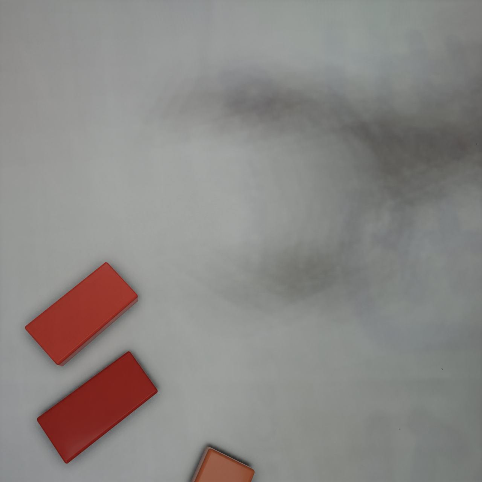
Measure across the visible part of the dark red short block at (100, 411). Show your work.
Real span ≈ 3.0 cm
Opposite edges: (81, 385), (112, 427)
Span in pixels = √((112 - 81)² + (427 - 385)²) = 52 px
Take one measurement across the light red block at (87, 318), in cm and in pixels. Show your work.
Real span ≈ 3.2 cm
Opposite edges: (65, 293), (100, 333)
Span in pixels = √((100 - 65)² + (333 - 293)²) = 53 px
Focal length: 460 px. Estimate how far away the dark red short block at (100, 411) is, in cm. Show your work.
Distance from the camera = focal length × real span / span in pixels = 460 × 3.0 / 52 = 26.5 cm
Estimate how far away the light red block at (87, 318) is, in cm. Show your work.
Distance from the camera = focal length × real span / span in pixels = 460 × 3.2 / 53 = 27.8 cm
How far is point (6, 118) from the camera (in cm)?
32.2
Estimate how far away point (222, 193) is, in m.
0.34
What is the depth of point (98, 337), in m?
0.29
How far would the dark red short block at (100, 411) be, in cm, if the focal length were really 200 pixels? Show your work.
Distance from the camera = focal length × real span / span in pixels = 200 × 3.0 / 52 = 11.5 cm
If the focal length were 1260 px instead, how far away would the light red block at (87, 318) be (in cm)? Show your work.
Distance from the camera = focal length × real span / span in pixels = 1260 × 3.2 / 53 = 76.1 cm
